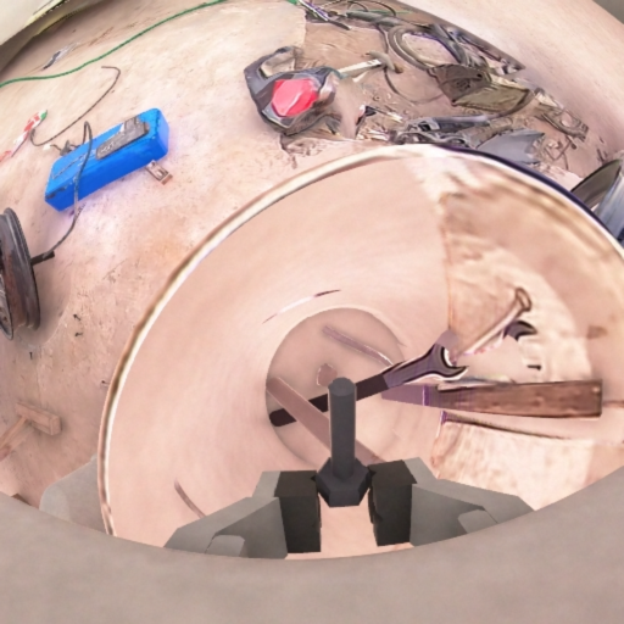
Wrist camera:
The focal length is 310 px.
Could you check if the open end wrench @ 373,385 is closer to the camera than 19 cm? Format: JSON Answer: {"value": false}
